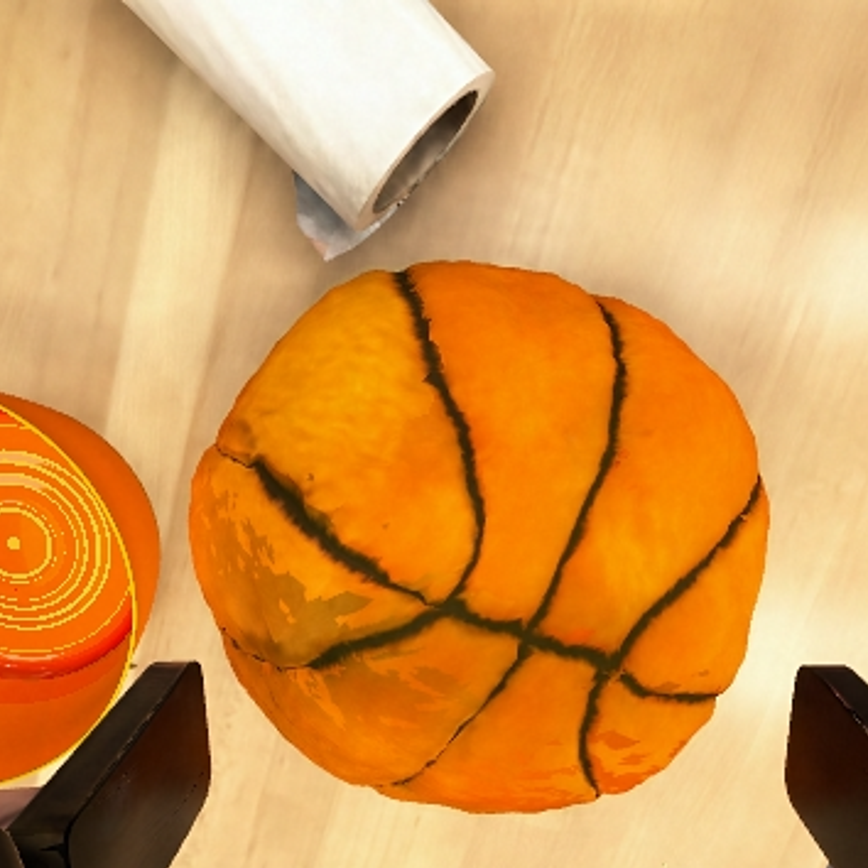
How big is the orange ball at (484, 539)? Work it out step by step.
True size ≈ 12.6 cm
Edges: (203, 446), (757, 630)
Size in the image = √((757 − 203)² + (630 − 446)²) = 584 px
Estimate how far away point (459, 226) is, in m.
0.223
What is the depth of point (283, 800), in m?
0.265
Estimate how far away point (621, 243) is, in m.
0.223
